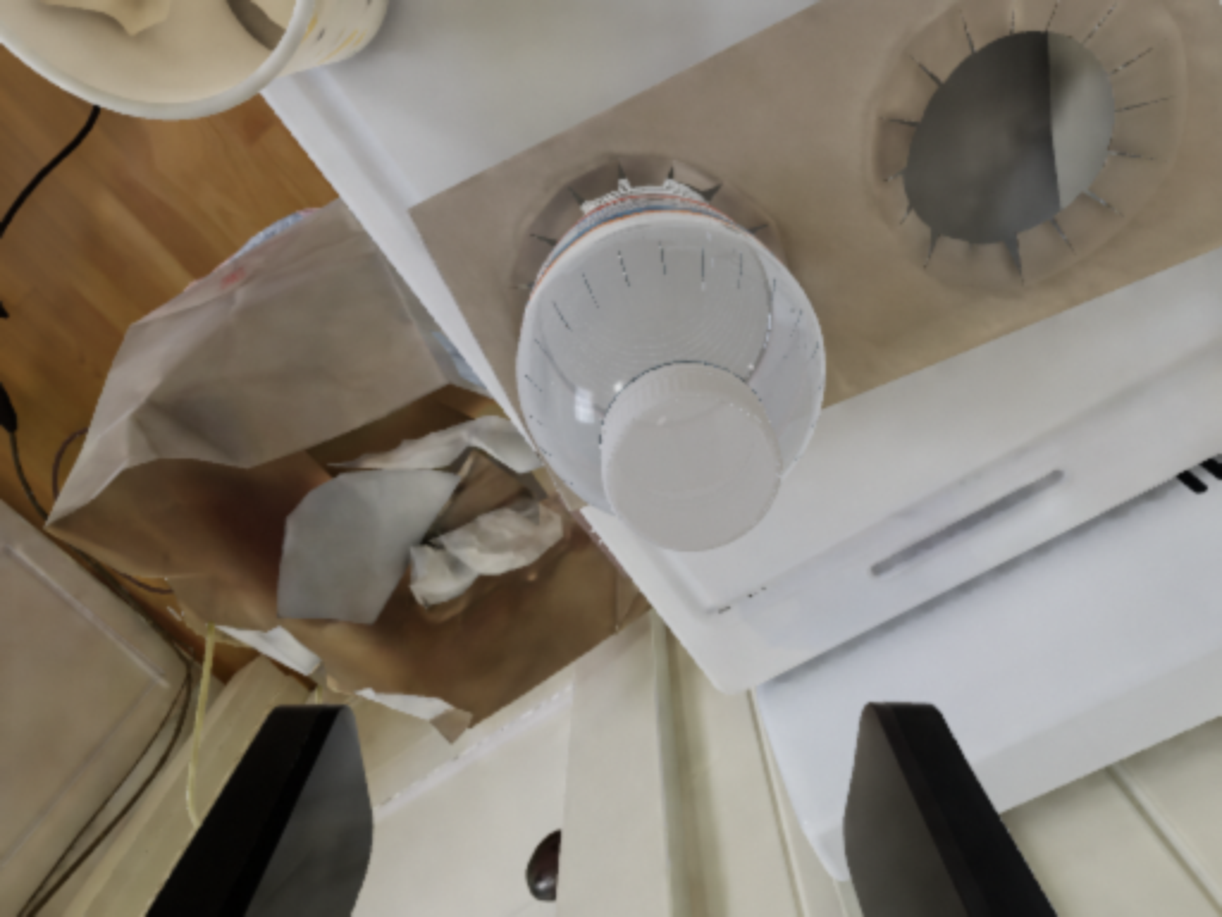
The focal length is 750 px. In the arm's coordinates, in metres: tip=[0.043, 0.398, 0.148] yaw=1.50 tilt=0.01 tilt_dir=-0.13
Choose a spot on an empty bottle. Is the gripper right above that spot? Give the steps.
Empty bottle: pixel (669, 266)
Going straight down, the gripper lands at: (608, 495)
Gap right in the picture ≈ 0.011 m
Gap up in the picture ≈ 0.040 m
Picture right, in the arm's axes = (cos(yaw), sin(yaw)) = (cos(1.50), sin(1.50)) = (0.071, 0.997)
Picture up, in the arm's axes = (-sin(yaw), cos(yaw)) = (-0.997, 0.071)
Move = gap right * picture right + gap up * picture up = 0.011 * (0.071, 0.997) + 0.040 * (-0.997, 0.071) = (-0.039, 0.014) m
New position = tip + move = (0.043, 0.398) + (-0.039, 0.014) = (0.004, 0.412) m
Length of the move = sqrt((-0.039)^2 + 0.014^2) = 0.041 m
Lined up (within 0.02 m)? 0.041 >= 0.02, so no
